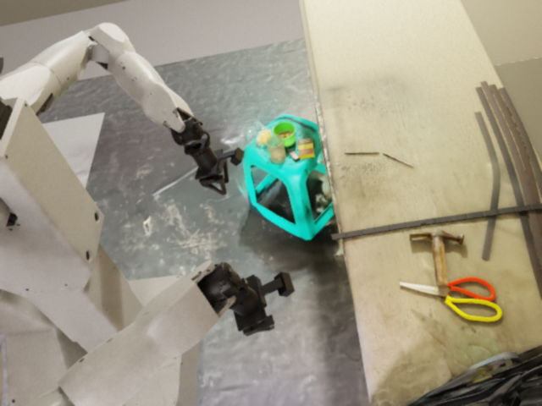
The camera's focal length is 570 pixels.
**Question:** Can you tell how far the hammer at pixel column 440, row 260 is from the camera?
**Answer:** Approximately 4.2 feet

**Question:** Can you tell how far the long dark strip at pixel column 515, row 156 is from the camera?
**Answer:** Approximately 4.7 feet

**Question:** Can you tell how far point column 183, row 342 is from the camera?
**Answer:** Approximately 3.2 feet

